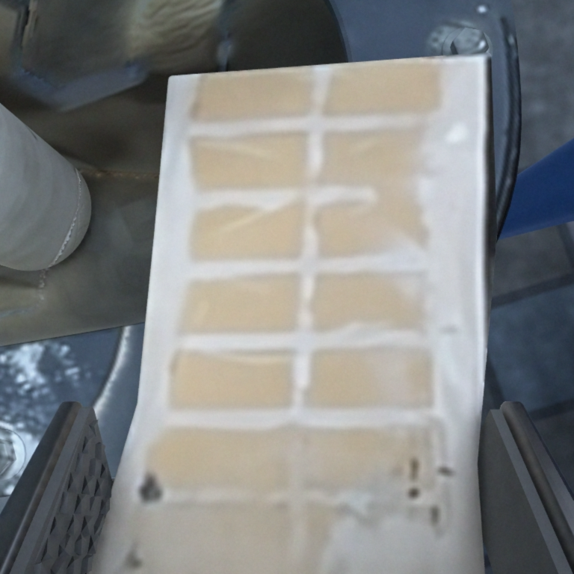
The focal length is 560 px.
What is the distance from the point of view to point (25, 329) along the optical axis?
10.19 inches

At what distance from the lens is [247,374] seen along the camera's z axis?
11.5cm

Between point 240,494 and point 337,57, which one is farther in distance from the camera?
point 337,57

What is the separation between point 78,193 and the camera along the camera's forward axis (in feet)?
0.85

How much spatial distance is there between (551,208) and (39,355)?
326mm

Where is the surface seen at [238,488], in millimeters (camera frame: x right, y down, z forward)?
(-10, 40, 112)

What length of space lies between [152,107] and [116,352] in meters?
0.15

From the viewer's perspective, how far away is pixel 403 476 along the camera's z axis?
0.11 metres

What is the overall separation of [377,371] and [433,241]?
0.095 ft

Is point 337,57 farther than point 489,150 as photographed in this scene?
Yes

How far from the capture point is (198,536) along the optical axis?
0.11 meters

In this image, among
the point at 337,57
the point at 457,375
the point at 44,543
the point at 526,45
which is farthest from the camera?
the point at 526,45

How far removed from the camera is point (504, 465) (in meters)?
0.10

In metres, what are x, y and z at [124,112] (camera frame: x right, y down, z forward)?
(-0.082, -0.088, 0.284)

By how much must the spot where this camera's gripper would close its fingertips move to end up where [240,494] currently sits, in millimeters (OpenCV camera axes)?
(-10, 9, 0)

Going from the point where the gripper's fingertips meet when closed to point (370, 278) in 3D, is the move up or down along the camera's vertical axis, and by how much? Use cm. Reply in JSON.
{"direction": "up", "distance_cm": 3.4}

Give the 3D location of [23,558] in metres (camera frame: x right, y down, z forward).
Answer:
(-0.037, 0.039, 0.080)

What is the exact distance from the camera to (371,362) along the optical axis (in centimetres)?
11.3

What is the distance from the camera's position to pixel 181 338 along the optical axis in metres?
0.12

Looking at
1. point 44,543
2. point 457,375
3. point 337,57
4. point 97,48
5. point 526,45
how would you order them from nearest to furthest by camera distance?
1. point 44,543
2. point 457,375
3. point 337,57
4. point 97,48
5. point 526,45

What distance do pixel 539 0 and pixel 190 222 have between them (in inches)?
25.03

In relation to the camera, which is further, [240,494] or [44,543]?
[240,494]

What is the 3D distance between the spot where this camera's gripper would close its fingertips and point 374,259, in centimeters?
4.2

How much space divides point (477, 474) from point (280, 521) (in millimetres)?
40

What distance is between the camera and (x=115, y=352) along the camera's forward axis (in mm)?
188

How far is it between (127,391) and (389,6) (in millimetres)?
158

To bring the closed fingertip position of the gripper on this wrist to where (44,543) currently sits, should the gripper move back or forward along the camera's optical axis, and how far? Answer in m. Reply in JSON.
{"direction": "back", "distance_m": 0.028}
